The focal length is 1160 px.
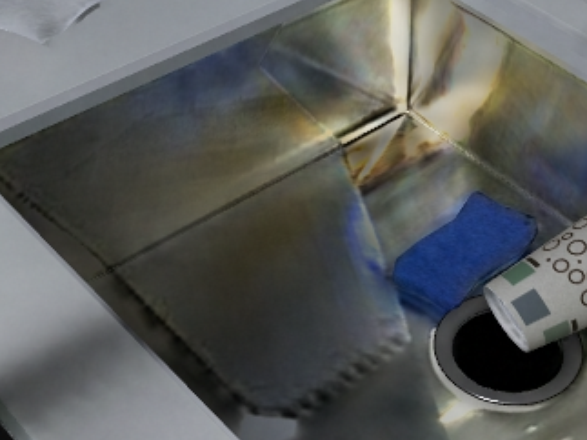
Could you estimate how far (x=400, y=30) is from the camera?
42.62 inches

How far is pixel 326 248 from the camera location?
100.9 cm

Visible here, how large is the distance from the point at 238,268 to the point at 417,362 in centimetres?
18.4

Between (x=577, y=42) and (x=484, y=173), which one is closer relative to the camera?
(x=577, y=42)

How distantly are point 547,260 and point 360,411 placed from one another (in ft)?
0.606

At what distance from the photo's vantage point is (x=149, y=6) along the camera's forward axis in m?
0.951

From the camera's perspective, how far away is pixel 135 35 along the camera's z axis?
92.0 centimetres

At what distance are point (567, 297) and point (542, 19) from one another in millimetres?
228

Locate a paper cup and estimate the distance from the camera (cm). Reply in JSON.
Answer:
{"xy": [557, 293], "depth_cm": 87.1}

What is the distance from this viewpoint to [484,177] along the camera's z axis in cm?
106.8

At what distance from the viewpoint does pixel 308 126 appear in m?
1.070

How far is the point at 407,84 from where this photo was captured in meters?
1.126

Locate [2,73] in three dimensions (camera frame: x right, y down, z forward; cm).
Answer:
(-21.4, -10.8, 88.9)

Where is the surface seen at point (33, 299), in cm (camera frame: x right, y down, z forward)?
(-15.4, 4.7, 71.1)

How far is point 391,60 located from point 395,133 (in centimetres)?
7.2

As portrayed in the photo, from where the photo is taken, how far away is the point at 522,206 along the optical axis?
103.5 cm

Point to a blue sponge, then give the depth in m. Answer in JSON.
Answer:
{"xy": [497, 240], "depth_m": 0.983}

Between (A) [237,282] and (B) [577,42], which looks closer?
(B) [577,42]

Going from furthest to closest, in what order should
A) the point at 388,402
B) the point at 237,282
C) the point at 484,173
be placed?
1. the point at 484,173
2. the point at 237,282
3. the point at 388,402
